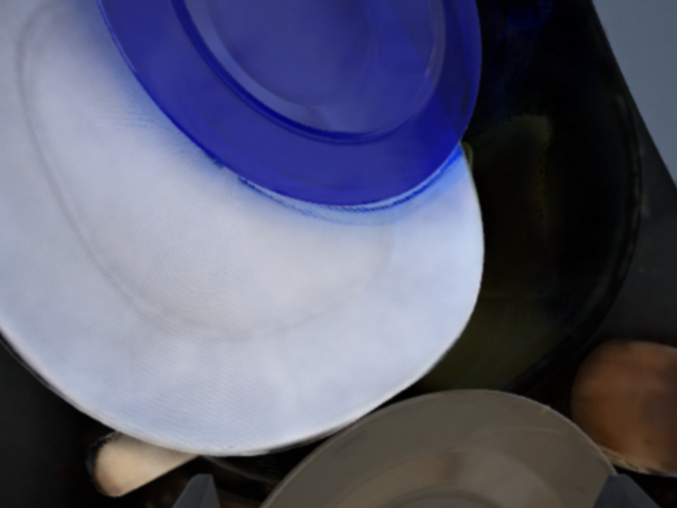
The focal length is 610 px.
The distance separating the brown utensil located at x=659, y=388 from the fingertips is 19 cm.
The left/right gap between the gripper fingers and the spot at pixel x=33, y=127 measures 13 cm left.
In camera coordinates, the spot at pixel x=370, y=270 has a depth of 30 cm.
